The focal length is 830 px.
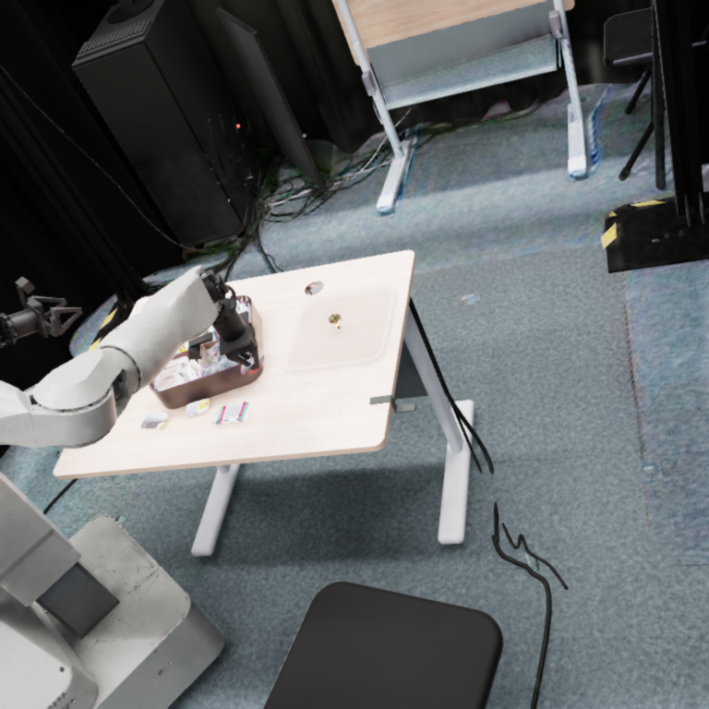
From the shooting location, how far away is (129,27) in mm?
3005

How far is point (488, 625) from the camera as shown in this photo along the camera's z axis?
4.746 feet

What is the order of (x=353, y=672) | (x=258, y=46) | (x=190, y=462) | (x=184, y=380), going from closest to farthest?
(x=353, y=672)
(x=190, y=462)
(x=184, y=380)
(x=258, y=46)

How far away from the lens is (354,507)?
230.6cm

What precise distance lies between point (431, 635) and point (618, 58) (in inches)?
77.73

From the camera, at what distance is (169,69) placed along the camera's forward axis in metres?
3.056

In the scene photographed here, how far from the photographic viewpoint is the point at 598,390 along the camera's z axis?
2.300m

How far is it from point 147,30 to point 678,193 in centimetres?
191.5

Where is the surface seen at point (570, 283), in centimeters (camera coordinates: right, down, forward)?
(68.7, -22.5, 263.8)

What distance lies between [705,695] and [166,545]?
149.2 centimetres

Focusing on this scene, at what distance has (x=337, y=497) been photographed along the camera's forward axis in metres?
2.354

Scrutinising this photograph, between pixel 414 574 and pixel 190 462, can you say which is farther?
pixel 414 574

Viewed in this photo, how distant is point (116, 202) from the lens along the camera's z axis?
11.054ft

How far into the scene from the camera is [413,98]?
326.9cm

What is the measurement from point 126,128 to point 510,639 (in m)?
2.308

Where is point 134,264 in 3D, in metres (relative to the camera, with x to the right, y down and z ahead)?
(-0.941, -0.385, 3.536)

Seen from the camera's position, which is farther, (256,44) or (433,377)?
(256,44)
